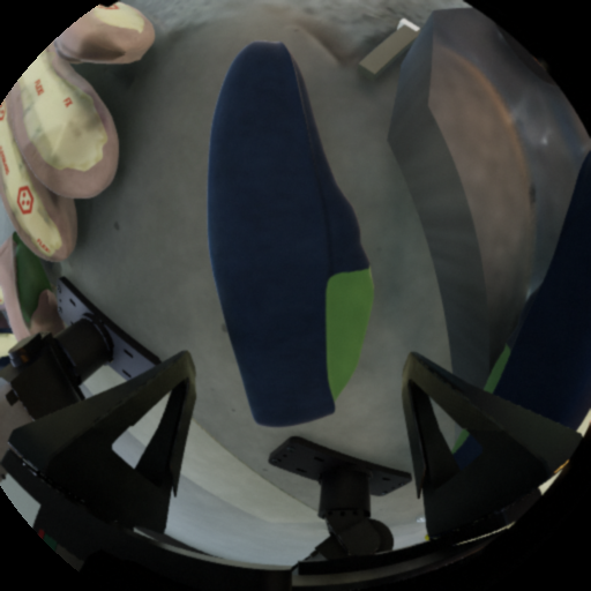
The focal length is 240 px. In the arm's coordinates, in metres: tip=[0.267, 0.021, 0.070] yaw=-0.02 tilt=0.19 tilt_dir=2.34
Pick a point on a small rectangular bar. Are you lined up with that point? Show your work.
Small rectangular bar: pixel (371, 67)
Going straight down, the gripper lands at: (303, 343)
Gap right in the picture ≈ 0.039 m
Gap up in the picture ≈ 0.165 m
Picture right, in the arm's axes = (cos(yaw), sin(yaw)) = (cos(-0.02), sin(-0.02)) = (1.000, -0.020)
Picture up, in the arm's axes = (-sin(yaw), cos(yaw)) = (0.020, 1.000)
Move = gap right × picture right + gap up × picture up = 0.039 × (1.000, -0.020) + 0.165 × (0.020, 1.000) = (0.042, 0.164) m
New position = tip + move = (0.267, 0.021) + (0.042, 0.164) = (0.309, 0.185) m
Length of the move = √(0.042² + 0.164²) = 0.169 m
Lined up (within 0.02 m)? 0.169 ≥ 0.02, so no
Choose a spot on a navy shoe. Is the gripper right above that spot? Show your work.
Navy shoe: pixel (277, 185)
Going straight down, the gripper lands at: (303, 343)
Gap right in the picture ≈ -0.007 m
Gap up in the picture ≈ 0.072 m
Picture right, in the arm's axes = (cos(yaw), sin(yaw)) = (cos(-0.02), sin(-0.02)) = (1.000, -0.020)
Picture up, in the arm's axes = (-sin(yaw), cos(yaw)) = (0.020, 1.000)
Move = gap right × picture right + gap up × picture up = -0.007 × (1.000, -0.020) + 0.072 × (0.020, 1.000) = (-0.006, 0.072) m
New position = tip + move = (0.267, 0.021) + (-0.006, 0.072) = (0.261, 0.093) m
Length of the move = √((-0.006)² + 0.072²) = 0.072 m
Lined up (within 0.02 m)? 0.072 ≥ 0.02, so no
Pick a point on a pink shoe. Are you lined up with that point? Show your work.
Pink shoe: pixel (85, 137)
Going straight down, the gripper lands at: (303, 343)
Gap right in the picture ≈ -0.183 m
Gap up in the picture ≈ 0.144 m
Picture right, in the arm's axes = (cos(yaw), sin(yaw)) = (cos(-0.02), sin(-0.02)) = (1.000, -0.020)
Picture up, in the arm's axes = (-sin(yaw), cos(yaw)) = (0.020, 1.000)
Move = gap right × picture right + gap up × picture up = -0.183 × (1.000, -0.020) + 0.144 × (0.020, 1.000) = (-0.180, 0.148) m
New position = tip + move = (0.267, 0.021) + (-0.180, 0.148) = (0.087, 0.169) m
Length of the move = √((-0.180)² + 0.148²) = 0.233 m
Lined up (within 0.02 m)? 0.233 ≥ 0.02, so no
